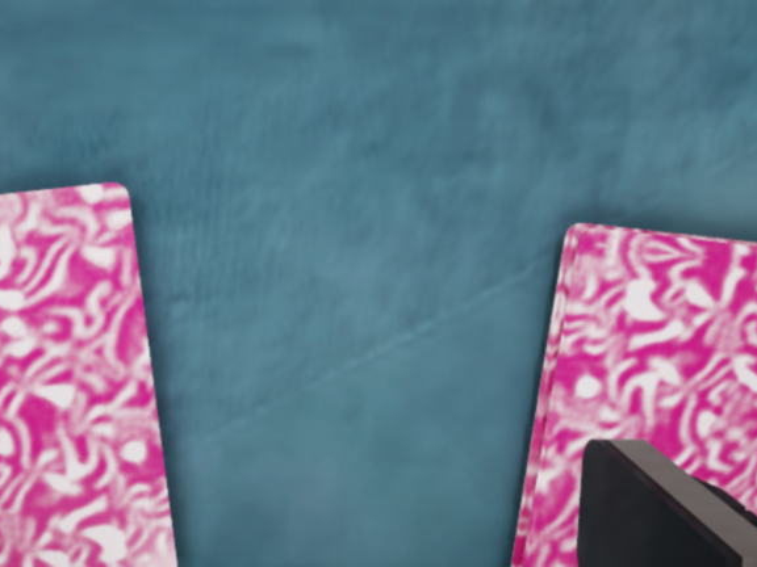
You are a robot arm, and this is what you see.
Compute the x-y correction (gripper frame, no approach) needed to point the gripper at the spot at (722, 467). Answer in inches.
3.7in to the right / 0.7in down

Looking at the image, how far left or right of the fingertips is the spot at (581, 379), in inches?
2.5in to the right

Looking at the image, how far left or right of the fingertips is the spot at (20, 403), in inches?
2.0in to the left

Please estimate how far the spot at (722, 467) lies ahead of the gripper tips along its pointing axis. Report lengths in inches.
2.0in

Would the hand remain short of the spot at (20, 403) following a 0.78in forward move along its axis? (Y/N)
Y

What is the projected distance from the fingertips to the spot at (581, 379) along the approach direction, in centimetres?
4.9cm

